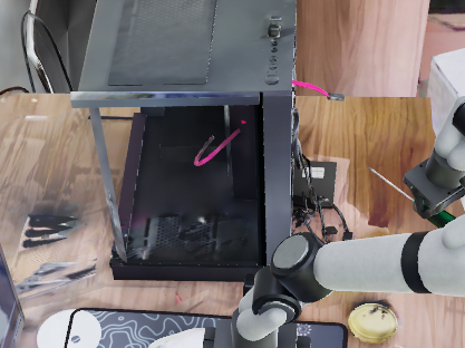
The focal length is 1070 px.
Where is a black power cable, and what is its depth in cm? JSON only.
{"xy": [300, 201], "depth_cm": 170.5}
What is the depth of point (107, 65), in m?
1.409
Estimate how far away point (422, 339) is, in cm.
155.0
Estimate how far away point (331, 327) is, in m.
1.577
